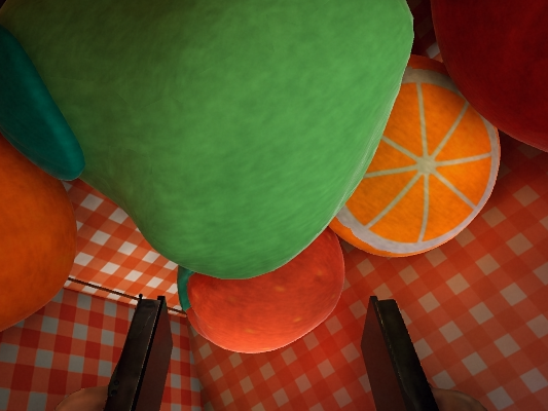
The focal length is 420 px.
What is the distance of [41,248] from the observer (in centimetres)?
8.7

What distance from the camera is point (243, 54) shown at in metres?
0.059

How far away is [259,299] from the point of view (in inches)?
4.35

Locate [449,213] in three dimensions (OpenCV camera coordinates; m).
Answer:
(0.047, 0.002, 0.114)

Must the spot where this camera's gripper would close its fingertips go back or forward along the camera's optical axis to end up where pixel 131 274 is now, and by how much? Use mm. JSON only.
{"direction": "forward", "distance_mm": 24}

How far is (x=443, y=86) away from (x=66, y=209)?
96mm

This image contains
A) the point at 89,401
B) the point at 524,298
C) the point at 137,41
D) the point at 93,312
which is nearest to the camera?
the point at 137,41

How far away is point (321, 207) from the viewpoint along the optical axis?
7.2cm

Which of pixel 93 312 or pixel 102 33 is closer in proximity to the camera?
pixel 102 33

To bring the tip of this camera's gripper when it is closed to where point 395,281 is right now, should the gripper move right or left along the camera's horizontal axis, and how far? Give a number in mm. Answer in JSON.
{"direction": "right", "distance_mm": 43}

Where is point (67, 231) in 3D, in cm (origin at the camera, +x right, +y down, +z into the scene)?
(-4.7, 0.6, 9.3)

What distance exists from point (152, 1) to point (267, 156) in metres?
0.029

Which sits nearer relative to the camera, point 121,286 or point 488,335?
point 488,335

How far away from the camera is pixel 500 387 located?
0.123 m

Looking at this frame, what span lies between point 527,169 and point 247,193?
4.15 inches

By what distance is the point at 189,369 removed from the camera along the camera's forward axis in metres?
0.169

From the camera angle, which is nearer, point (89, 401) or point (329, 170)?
point (329, 170)

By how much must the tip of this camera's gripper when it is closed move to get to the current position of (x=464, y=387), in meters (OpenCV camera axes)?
(0.059, 0.023, 0.001)

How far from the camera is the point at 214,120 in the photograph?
0.060 metres

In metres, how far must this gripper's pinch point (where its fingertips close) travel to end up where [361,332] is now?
0.039

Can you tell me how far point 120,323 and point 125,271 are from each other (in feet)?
0.067

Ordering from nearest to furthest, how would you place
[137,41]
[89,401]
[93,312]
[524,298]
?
[137,41] → [89,401] → [524,298] → [93,312]

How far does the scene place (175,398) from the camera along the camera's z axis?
157 millimetres

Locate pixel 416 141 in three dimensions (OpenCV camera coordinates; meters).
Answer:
(0.036, -0.016, 0.107)

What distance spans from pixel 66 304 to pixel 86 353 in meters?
0.018

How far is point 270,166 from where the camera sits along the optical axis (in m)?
0.063

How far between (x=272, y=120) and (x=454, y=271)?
9.9 cm
